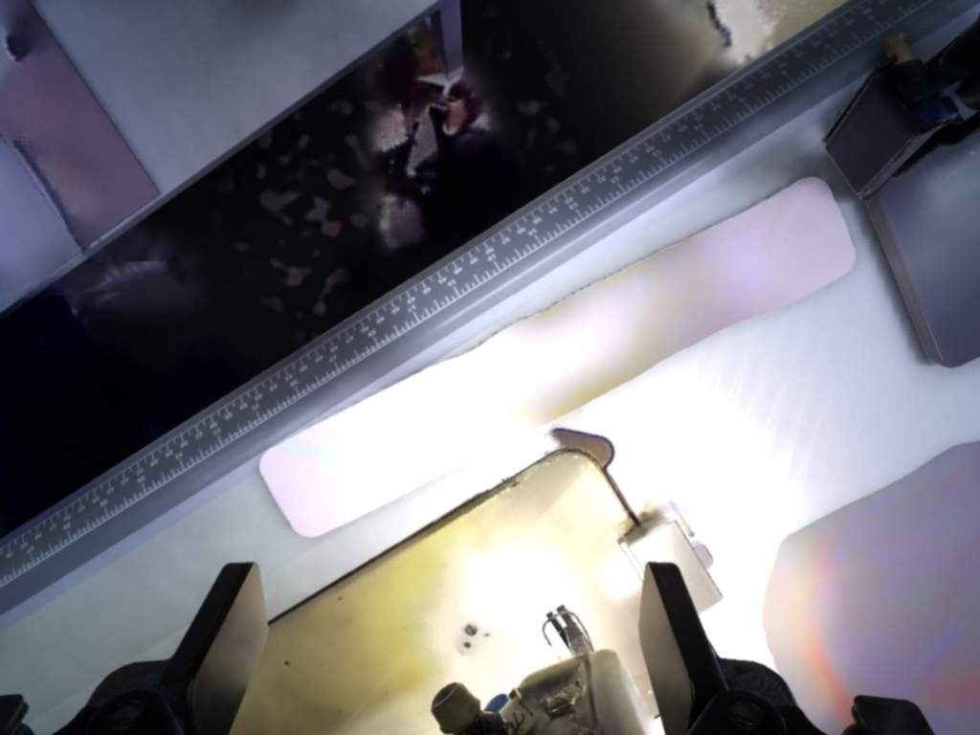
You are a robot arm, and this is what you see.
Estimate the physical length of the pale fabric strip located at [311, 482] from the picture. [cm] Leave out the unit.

33.9

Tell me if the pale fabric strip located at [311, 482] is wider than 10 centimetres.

no

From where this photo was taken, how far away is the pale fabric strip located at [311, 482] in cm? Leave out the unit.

38.1

